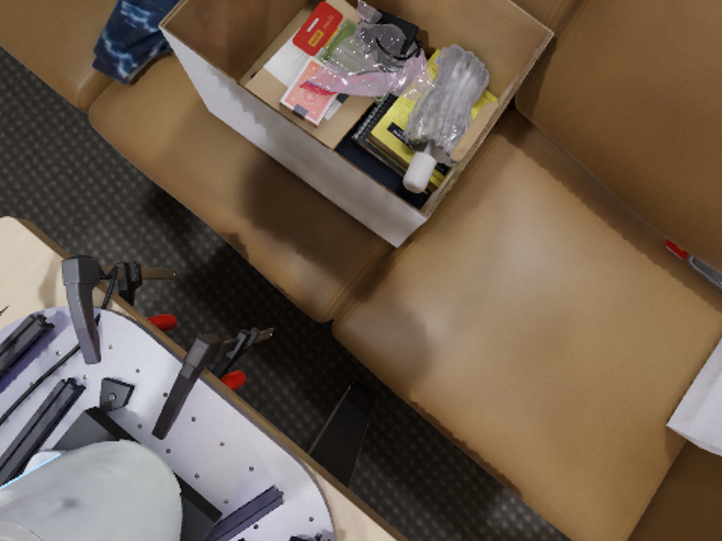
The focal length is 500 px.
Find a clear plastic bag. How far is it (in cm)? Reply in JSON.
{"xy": [391, 43], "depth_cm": 76.8}
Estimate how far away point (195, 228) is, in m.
1.302
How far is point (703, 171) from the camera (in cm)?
68.6
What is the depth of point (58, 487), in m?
0.408
